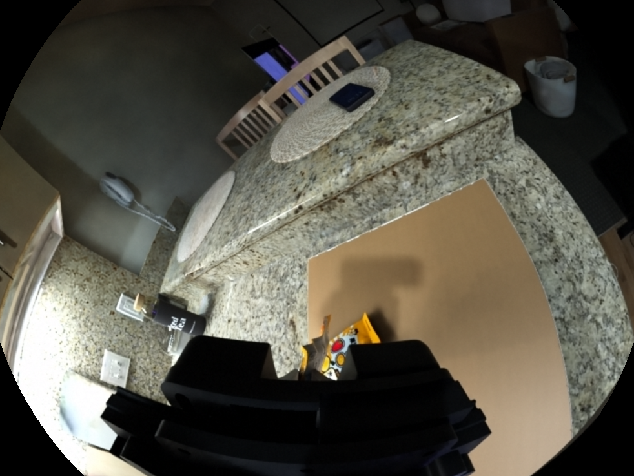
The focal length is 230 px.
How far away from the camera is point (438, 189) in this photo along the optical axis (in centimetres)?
34.2

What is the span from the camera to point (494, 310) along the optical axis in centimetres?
18.1

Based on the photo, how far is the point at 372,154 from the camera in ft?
1.017

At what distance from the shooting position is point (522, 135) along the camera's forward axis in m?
0.994

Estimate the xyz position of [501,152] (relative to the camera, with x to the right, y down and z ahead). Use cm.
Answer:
(31.2, -14.3, 28.1)

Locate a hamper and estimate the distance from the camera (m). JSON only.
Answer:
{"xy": [537, 97], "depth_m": 0.846}

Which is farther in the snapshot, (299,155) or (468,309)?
(299,155)

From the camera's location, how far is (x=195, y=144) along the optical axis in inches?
47.79

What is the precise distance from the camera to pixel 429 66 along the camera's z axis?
33.3 cm

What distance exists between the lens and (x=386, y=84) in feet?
1.267

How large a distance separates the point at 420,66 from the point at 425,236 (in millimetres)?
370

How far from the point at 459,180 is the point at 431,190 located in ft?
0.172

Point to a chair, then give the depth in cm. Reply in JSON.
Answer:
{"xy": [254, 103], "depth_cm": 115.5}

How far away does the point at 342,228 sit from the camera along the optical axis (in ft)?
1.468

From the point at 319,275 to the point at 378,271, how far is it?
0.345 feet

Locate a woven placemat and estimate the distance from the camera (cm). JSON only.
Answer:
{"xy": [317, 115], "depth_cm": 51.8}

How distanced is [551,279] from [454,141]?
236 mm

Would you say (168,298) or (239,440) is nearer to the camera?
(239,440)

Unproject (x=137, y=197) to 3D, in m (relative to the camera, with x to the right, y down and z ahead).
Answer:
(-0.819, -0.181, 0.816)

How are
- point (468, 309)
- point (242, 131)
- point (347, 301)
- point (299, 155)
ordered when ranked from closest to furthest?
point (468, 309)
point (347, 301)
point (299, 155)
point (242, 131)
